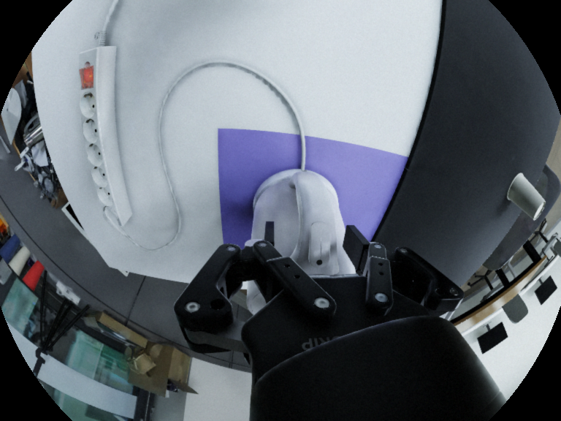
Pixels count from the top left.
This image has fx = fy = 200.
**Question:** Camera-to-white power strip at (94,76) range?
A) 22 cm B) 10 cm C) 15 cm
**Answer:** C)

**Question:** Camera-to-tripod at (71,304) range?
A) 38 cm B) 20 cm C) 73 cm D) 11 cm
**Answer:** C)

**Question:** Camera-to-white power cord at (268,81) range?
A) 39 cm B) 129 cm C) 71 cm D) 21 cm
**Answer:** D)

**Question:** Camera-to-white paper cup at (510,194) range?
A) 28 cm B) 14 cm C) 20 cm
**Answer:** A)

